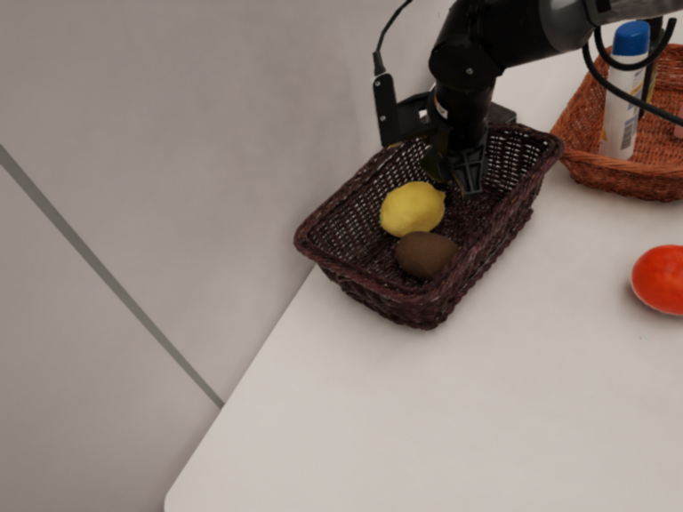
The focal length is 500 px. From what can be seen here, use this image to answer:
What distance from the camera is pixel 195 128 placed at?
1.424 feet

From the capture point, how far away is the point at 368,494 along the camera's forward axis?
1.498ft

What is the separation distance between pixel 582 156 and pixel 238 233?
41.8cm

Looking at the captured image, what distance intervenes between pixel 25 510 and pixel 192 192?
0.905 ft

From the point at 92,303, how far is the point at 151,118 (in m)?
0.151

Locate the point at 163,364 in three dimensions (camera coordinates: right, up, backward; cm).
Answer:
(-16.4, -10.0, -45.8)

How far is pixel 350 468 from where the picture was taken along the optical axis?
476mm

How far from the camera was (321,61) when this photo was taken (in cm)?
58.5

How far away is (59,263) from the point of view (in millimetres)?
350

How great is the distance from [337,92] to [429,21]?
0.396 meters

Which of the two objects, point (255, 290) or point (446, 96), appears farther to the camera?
point (255, 290)

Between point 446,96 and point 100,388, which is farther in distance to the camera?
point 446,96

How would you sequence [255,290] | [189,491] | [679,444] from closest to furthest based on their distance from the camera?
1. [679,444]
2. [189,491]
3. [255,290]

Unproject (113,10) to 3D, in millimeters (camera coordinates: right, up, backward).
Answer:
(-158, 171, -346)

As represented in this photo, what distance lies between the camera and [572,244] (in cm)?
60.2

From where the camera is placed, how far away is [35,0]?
0.301 metres

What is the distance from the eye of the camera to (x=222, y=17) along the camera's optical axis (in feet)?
1.425
